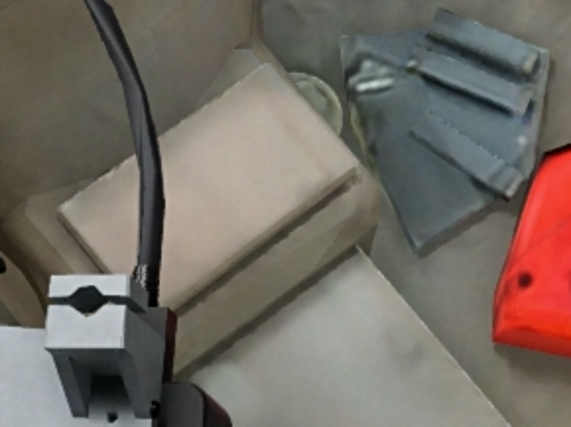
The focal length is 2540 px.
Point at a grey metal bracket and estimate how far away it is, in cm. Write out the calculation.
Pixel: (457, 79)
Endpoints: (362, 152), (549, 59)
Span in pixels = sqrt((549 - 362)^2 + (152 - 59)^2) = 209 px
Real span: about 7.2 cm
Depth = focal length * real span / span in pixels = 2540 * 7.2 / 209 = 87.5 cm
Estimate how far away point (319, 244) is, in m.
0.74
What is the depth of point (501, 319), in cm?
82.5
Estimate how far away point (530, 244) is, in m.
0.82
